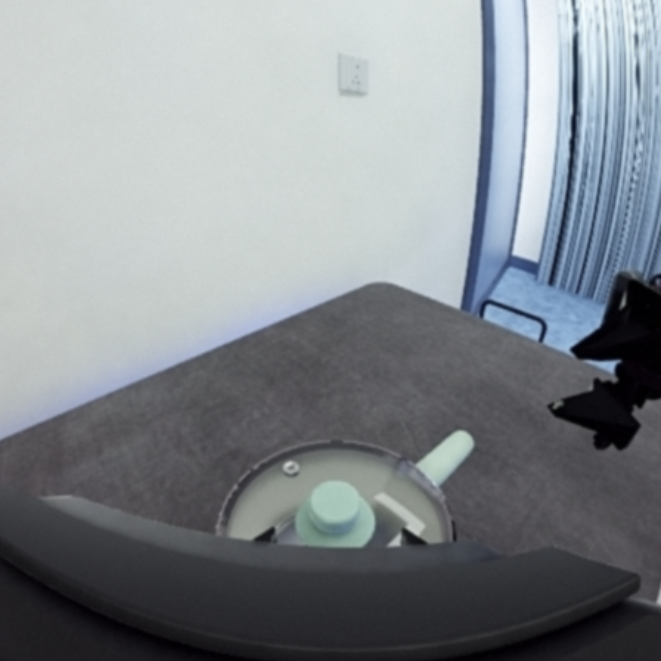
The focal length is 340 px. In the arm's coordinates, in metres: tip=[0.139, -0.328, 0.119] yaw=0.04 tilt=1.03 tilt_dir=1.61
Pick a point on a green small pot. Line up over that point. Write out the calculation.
Green small pot: at (453, 449)
Spot straight below the gripper: (338, 563)
Gap right in the image ~ 0.102 m
Gap up in the image ~ 0.114 m
Image right, in the arm's axes = (cos(yaw), sin(yaw)) = (cos(0.04), sin(0.04)) = (0.999, 0.040)
Image up, in the arm's axes = (-sin(yaw), cos(yaw)) = (-0.040, 0.999)
Move = gap right * image right + gap up * image up = 0.102 * (0.999, 0.040) + 0.114 * (-0.040, 0.999) = (0.097, 0.118) m
Target = tip + move = (0.139, -0.328) + (0.097, 0.118) = (0.236, -0.210) m
Length of the move = sqrt(0.097**2 + 0.118**2) = 0.153 m
Lined up already (within 0.02 m)? 0.153 >= 0.02, so no
